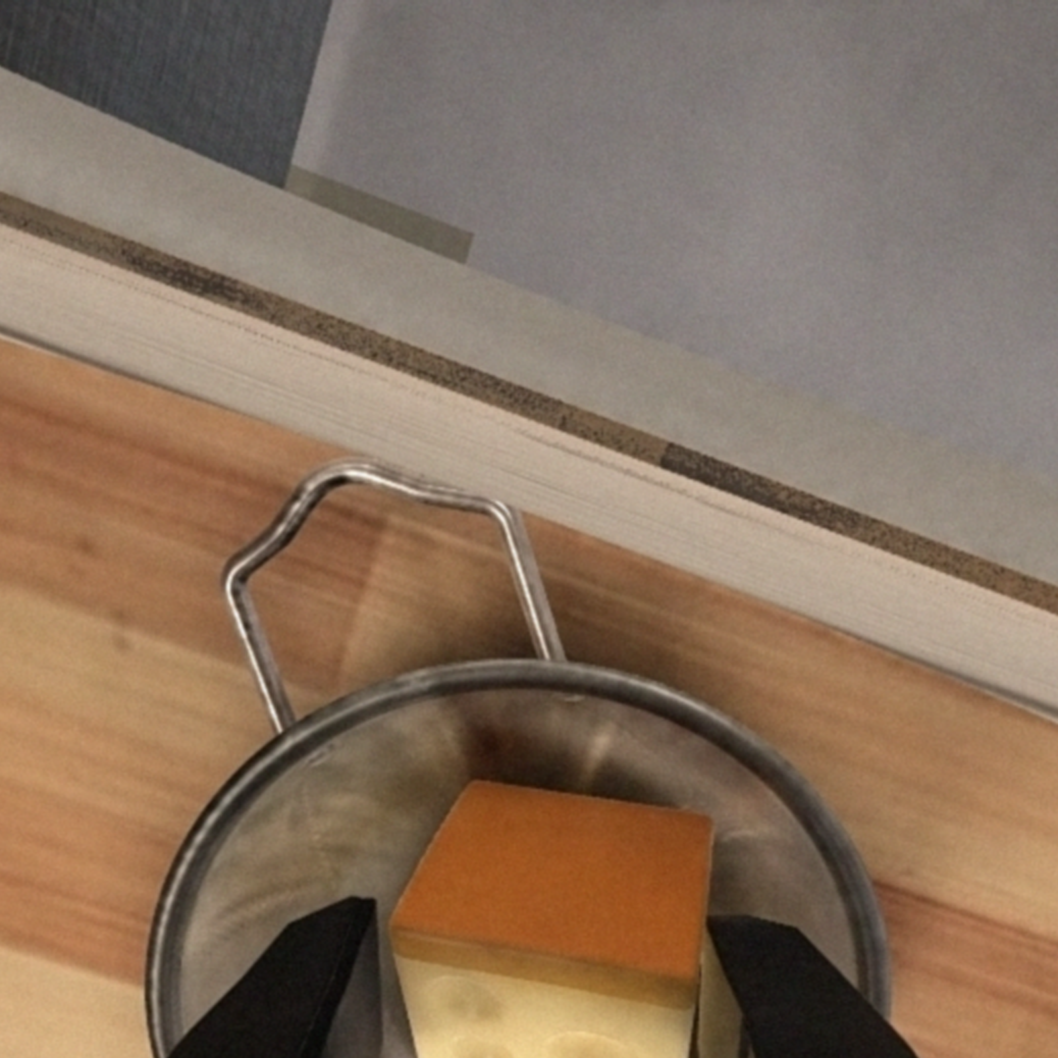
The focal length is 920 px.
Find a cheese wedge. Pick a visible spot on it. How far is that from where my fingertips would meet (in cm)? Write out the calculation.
Where the fingertips would meet: at (547, 983), depth ≈ 12.4 cm
Cheese wedge: at (498, 932), depth ≈ 10.7 cm
Ahead = object depth − fingertip depth = 10.7 − 12.4 = -1.7 cm
Right of the fingertips ≈ -0.5 cm
Down from the fingertips ≈ -1.2 cm
Distance = √(ahead² + right² + down²) = √((-1.7)² + (-0.5)² + (-1.2)²) = 2.1 cm
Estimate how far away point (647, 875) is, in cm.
11.7
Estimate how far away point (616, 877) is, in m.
0.116
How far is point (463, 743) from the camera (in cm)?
13.5
